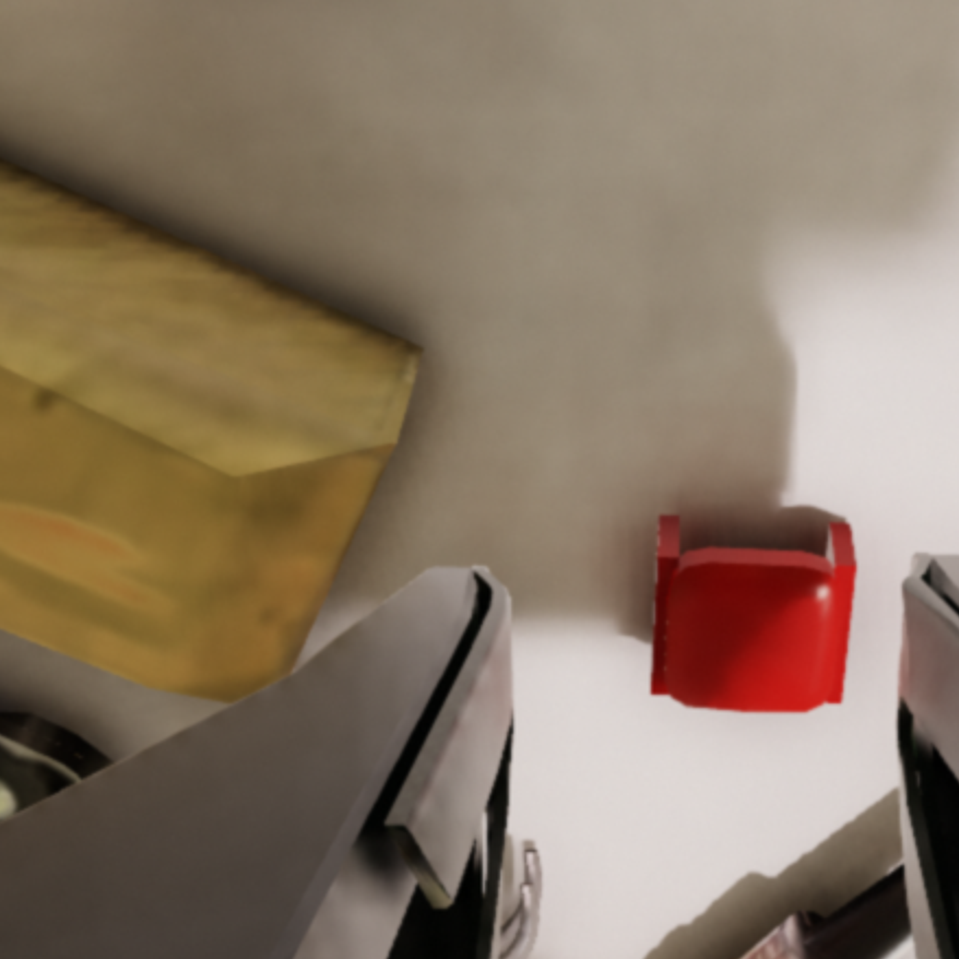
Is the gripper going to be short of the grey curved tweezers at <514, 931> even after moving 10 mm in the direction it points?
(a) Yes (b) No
(a) Yes

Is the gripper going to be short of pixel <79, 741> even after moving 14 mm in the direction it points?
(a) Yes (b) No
(a) Yes

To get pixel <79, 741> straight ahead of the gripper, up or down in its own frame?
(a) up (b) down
(b) down

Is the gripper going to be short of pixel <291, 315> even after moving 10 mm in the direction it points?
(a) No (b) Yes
(b) Yes

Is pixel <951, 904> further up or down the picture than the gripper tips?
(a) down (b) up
(a) down

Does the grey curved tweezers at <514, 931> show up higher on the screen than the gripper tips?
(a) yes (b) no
(b) no

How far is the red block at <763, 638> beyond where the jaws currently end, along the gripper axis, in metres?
0.017 m

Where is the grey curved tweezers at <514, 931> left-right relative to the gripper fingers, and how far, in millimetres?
left: 17 mm

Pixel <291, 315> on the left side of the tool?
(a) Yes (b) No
(a) Yes

